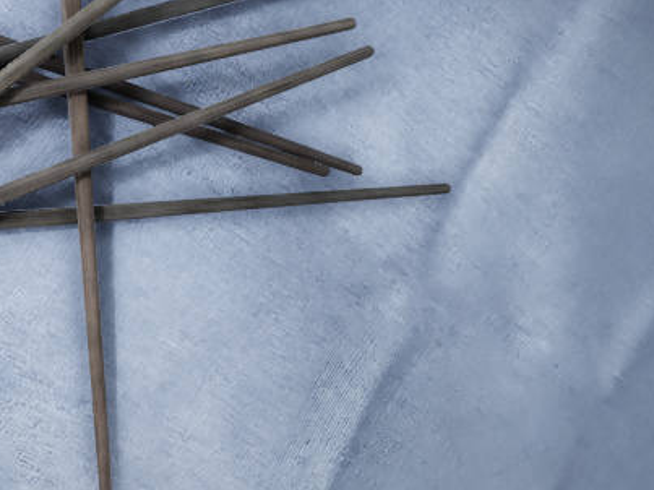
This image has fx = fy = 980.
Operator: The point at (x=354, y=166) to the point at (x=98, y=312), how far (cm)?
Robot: About 11.5 centimetres.
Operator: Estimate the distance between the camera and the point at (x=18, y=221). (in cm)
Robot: About 34.3 centimetres.
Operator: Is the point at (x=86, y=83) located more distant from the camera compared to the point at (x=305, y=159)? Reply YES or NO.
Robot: NO.
